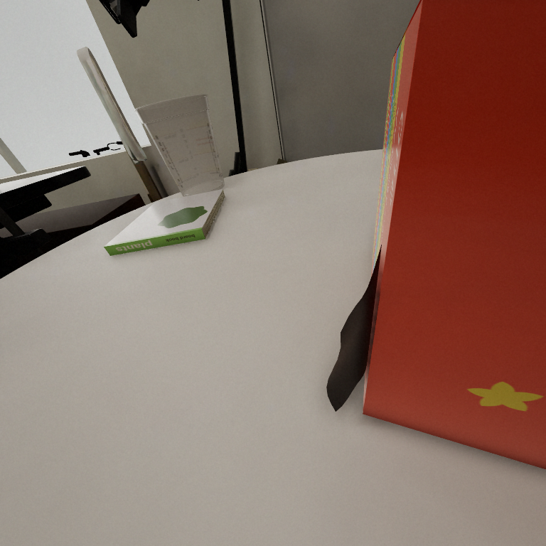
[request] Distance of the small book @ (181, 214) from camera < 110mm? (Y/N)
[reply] N
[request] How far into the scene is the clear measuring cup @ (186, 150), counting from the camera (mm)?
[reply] roughly 282mm
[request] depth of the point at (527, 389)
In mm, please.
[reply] roughly 43mm
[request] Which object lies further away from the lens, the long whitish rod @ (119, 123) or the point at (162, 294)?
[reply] the long whitish rod @ (119, 123)
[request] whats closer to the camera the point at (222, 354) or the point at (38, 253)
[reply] the point at (222, 354)
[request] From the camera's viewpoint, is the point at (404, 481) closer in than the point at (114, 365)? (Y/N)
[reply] Y
